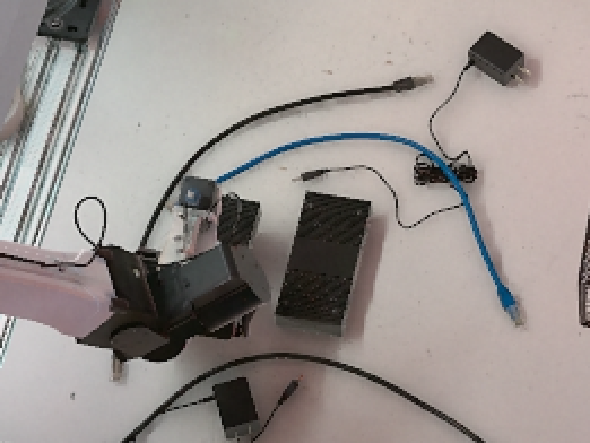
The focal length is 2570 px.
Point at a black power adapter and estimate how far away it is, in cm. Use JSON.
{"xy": [491, 46], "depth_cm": 265.5}
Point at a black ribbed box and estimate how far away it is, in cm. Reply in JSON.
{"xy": [308, 267], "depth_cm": 251.1}
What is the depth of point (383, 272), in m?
2.540
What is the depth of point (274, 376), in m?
2.477
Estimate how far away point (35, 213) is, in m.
2.567
